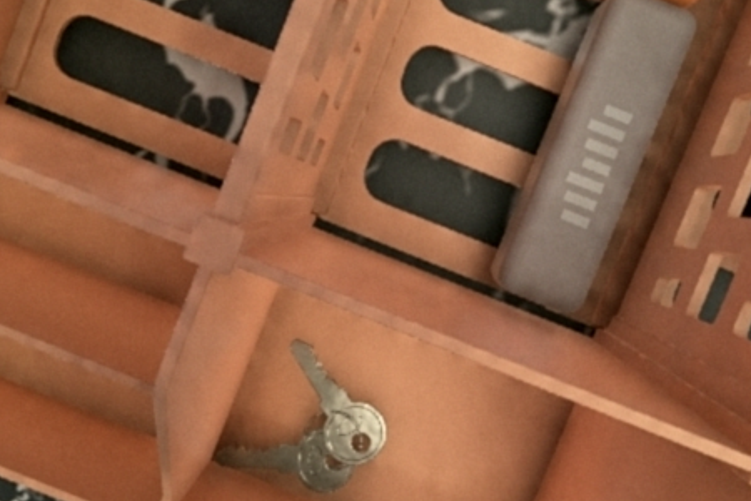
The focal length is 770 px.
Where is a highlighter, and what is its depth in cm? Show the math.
Pixel: (541, 244)
Endpoints: (580, 43), (675, 79)
Span in the image = sqrt((675 - 580)^2 + (79 - 43)^2) = 102 px
Actual span: about 2.4 cm
Distance from the camera = focal length * actual span / span in the image = 770 * 2.4 / 102 = 18.1 cm
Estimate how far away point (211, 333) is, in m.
0.120
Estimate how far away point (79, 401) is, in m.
0.192
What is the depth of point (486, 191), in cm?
19.1
